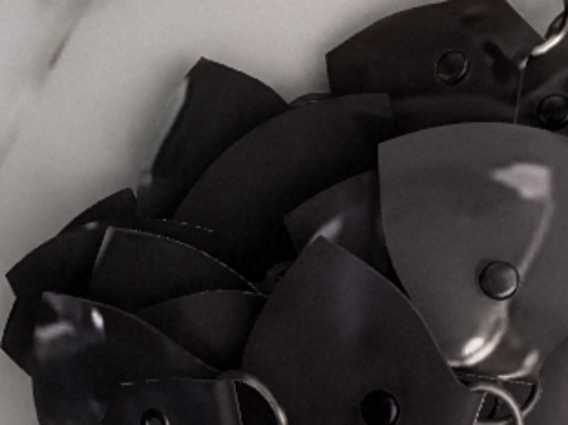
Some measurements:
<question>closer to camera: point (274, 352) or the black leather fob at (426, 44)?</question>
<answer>point (274, 352)</answer>
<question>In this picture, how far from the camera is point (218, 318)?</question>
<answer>roughly 6.7 inches</answer>
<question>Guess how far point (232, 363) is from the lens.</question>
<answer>roughly 6.7 inches</answer>
